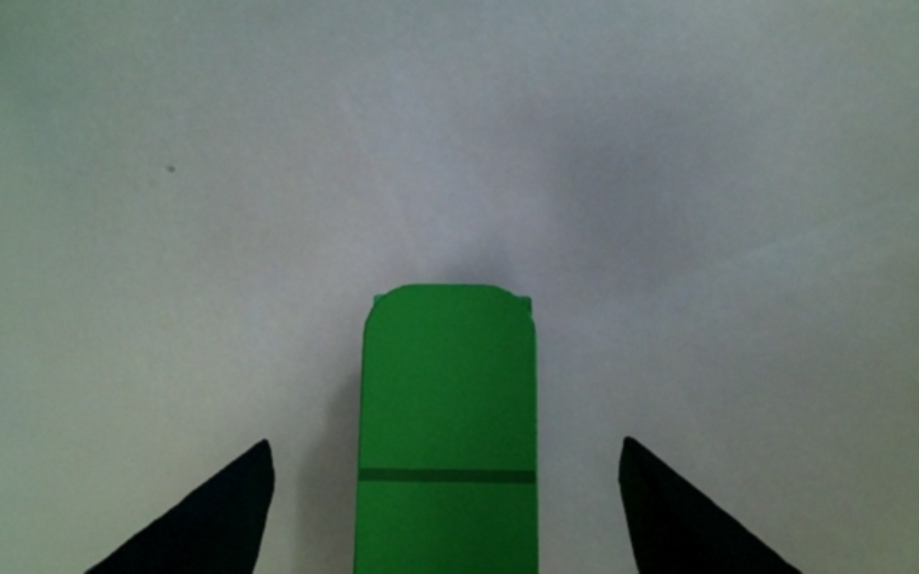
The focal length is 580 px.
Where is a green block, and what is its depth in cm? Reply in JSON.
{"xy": [425, 399], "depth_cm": 9.1}
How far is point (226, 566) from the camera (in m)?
0.088
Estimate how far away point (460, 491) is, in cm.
8.8
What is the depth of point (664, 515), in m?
0.086
